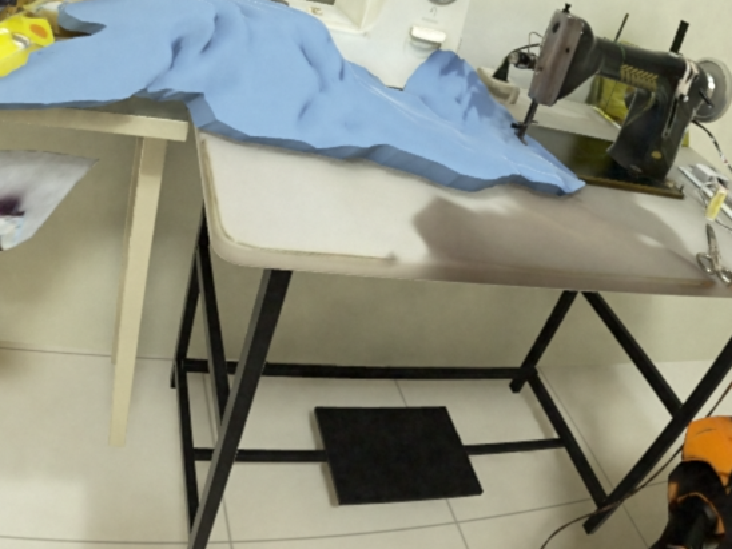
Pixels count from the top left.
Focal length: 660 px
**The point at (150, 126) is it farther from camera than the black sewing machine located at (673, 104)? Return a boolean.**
false

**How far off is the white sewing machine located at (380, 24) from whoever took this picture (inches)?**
35

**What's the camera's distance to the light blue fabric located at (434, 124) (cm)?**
80

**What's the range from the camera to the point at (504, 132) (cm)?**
91

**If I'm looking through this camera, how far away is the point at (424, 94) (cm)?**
91

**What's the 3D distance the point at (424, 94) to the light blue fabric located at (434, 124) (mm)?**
132

